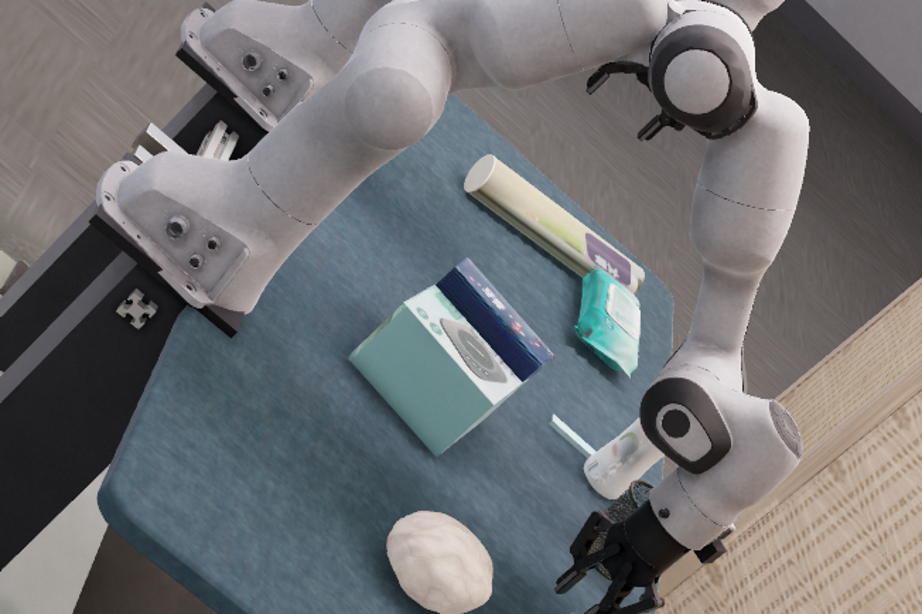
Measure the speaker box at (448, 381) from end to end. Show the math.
Real size: about 16.2 cm
Endpoints: (389, 317), (482, 419)
Apparent size = sqrt((482 - 389)^2 + (419 - 317)^2) = 138 px
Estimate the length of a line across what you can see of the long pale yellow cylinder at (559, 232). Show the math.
Real size: about 6.1 cm
Endpoints: (547, 250), (572, 216)
Apparent size = sqrt((572 - 547)^2 + (250 - 216)^2) = 42 px
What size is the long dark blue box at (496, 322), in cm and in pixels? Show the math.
Real size: about 16.0 cm
Endpoints: (451, 270), (539, 370)
Apparent size = sqrt((539 - 451)^2 + (370 - 270)^2) = 133 px
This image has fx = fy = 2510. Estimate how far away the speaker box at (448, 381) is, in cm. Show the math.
Depth = focal length * real size / apparent size = 2510 * 16.2 / 138 = 294.7 cm
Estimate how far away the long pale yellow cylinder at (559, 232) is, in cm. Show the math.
Depth = focal length * real size / apparent size = 2510 * 6.1 / 42 = 364.5 cm
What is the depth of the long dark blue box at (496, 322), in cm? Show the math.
Depth = focal length * real size / apparent size = 2510 * 16.0 / 133 = 302.0 cm
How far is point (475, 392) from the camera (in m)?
2.92
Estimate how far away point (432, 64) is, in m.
2.63
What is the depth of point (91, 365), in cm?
283.2
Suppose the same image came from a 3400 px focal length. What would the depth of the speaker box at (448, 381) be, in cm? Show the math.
Depth = focal length * real size / apparent size = 3400 * 16.2 / 138 = 399.1 cm
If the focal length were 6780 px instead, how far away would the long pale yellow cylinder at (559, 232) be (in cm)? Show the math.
Depth = focal length * real size / apparent size = 6780 * 6.1 / 42 = 984.7 cm
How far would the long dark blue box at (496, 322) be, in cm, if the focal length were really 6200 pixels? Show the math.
Depth = focal length * real size / apparent size = 6200 * 16.0 / 133 = 745.9 cm
